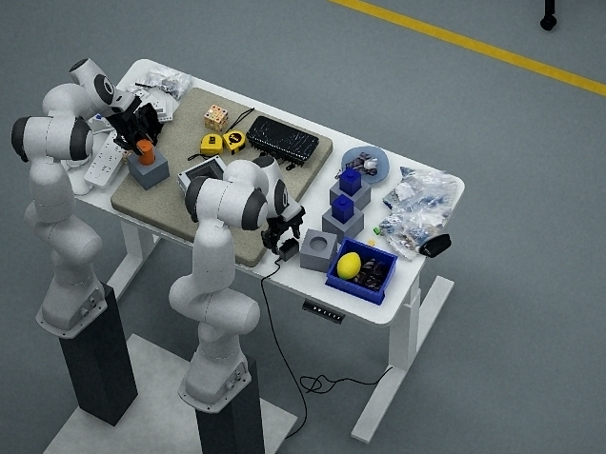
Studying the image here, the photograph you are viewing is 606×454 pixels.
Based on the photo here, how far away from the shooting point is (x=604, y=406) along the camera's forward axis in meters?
5.030

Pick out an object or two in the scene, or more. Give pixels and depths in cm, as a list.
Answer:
- blue block (350, 179): 452.5 cm
- glossy black box (272, 139): 466.6 cm
- black power adapter (286, 254): 449.8 cm
- white power strip (110, 163): 472.5 cm
- blue crate (340, 284): 445.0 cm

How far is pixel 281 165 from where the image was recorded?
15.368 feet

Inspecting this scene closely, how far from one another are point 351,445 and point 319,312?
0.697 meters

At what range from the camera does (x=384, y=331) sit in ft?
17.125

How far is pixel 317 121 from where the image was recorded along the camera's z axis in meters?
5.771

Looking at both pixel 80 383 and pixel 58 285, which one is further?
pixel 80 383

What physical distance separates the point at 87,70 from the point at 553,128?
209.1 cm

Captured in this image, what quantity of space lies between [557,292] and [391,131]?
929mm

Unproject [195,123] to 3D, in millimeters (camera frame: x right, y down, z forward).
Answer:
(-342, -331, 4790)

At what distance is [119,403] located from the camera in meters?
4.913

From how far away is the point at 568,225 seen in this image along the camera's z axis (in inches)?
215.06

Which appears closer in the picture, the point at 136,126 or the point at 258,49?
the point at 136,126

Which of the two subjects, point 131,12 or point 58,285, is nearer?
point 58,285

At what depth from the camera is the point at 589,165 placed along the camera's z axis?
561.8 cm

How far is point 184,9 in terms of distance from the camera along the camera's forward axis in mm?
6126

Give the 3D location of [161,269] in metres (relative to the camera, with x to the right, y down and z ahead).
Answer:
(-0.508, 0.154, 5.391)

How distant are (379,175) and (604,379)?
111.1cm
